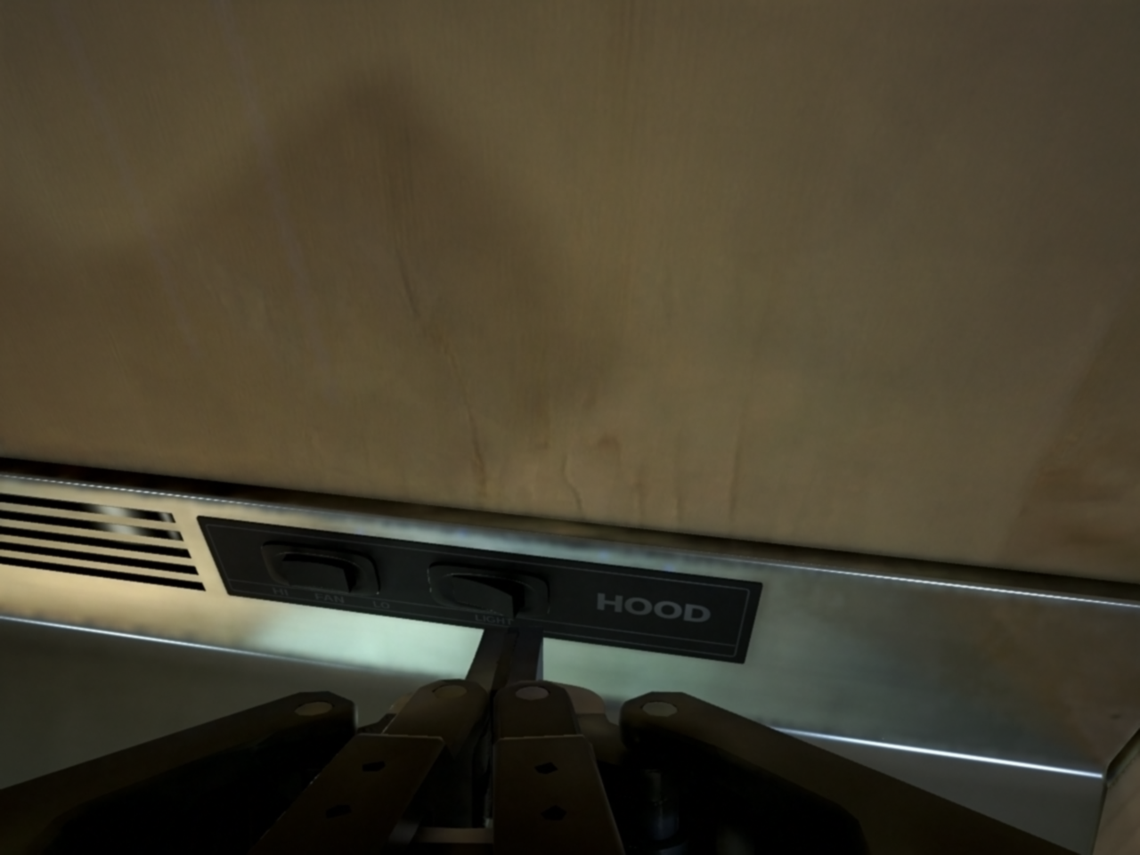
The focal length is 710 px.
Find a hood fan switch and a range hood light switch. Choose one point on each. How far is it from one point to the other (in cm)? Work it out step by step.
Hood fan switch: at (310, 568), depth ≈ 18.6 cm
Range hood light switch: at (492, 590), depth ≈ 17.8 cm
Difference in the image plane ≈ 4.9 cm
Depth difference = 18.6 − 17.8 = 0.8 cm
Total distance = √(difference in the image plane² + depth difference²) = √(4.9² + 0.8²) = 5.0 cm
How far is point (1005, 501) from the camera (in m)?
0.15
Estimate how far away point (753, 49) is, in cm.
10.8
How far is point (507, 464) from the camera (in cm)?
16.4
